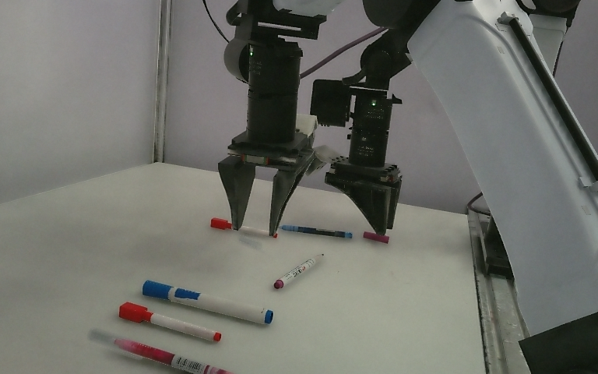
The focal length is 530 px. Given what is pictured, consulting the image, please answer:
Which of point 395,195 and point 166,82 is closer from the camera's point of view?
point 395,195

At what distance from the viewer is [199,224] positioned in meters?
0.832

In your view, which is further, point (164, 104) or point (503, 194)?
point (164, 104)

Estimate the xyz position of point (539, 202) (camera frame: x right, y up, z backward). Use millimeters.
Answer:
(122, -8, -270)

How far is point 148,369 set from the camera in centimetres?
44.5

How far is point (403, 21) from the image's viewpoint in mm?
336

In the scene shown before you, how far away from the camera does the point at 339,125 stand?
813mm

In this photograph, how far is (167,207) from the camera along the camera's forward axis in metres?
0.902

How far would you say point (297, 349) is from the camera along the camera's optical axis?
0.502 metres

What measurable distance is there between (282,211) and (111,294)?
0.208 metres

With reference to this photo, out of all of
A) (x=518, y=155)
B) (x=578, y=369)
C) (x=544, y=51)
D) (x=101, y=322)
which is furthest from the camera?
(x=544, y=51)

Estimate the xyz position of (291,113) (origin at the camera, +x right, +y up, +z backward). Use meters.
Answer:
(-0.008, 0.083, -0.600)

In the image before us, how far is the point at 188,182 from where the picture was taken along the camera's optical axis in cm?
108.9

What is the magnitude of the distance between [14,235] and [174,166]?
1.781 ft

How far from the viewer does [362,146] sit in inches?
31.63

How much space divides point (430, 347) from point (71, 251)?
44.8 cm

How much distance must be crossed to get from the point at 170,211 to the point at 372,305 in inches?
16.19
